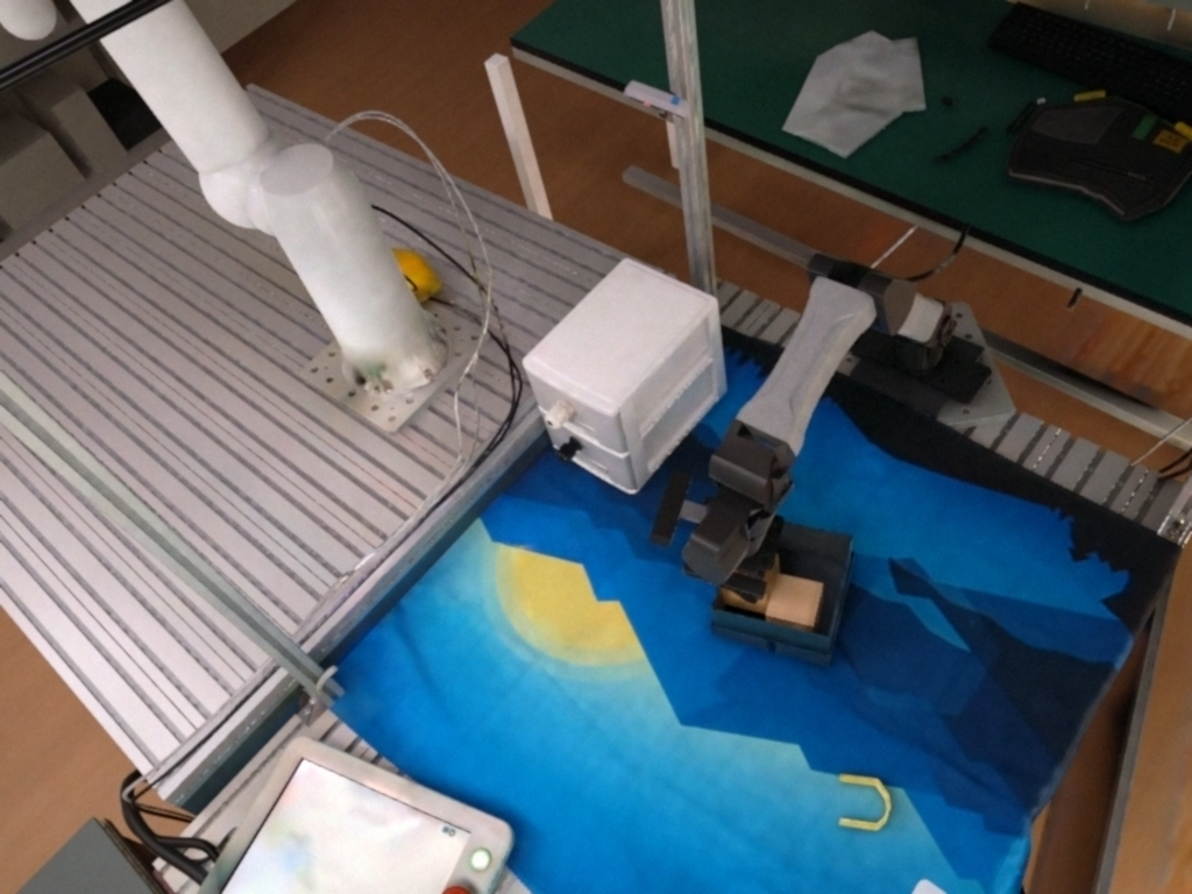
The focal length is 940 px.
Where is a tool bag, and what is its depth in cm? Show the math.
Pixel: (1128, 155)
Edge pixels: (1025, 124), (1183, 181)
Size in the image = sqrt((1183 - 1025)^2 + (181 - 124)^2) = 168 px
Actual size: about 27.4 cm
Distance from the camera = focal length * actual size / size in the image = 940 * 27.4 / 168 = 153.3 cm
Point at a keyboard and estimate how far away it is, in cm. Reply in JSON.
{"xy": [1091, 50], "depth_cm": 175.4}
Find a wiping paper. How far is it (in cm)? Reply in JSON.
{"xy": [845, 114], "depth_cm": 178.4}
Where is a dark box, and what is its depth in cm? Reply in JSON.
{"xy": [749, 639], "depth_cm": 119.1}
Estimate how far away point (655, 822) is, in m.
1.11
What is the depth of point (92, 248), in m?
1.85
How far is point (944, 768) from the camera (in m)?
1.08
